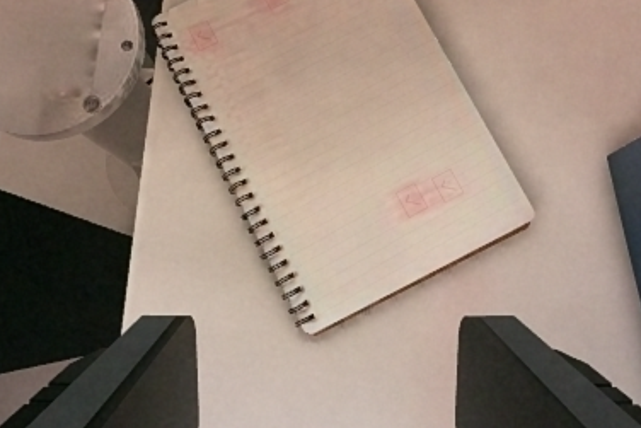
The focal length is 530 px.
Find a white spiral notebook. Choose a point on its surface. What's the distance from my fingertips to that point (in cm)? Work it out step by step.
Where the fingertips would meet: at (327, 393), depth ≈ 7.5 cm
White spiral notebook: at (307, 149), depth ≈ 30.0 cm
Ahead = object depth - fingertip depth = 30.0 - 7.5 = 22.5 cm
Right of the fingertips ≈ -0.7 cm
Down from the fingertips ≈ -6.2 cm
Total distance = √(ahead² + right² + down²) = √(22.5² + (-0.7)² + (-6.2)²) = 23.3 cm
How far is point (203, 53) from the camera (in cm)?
31.1
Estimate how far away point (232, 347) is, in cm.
29.1
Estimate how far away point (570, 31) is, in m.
0.320
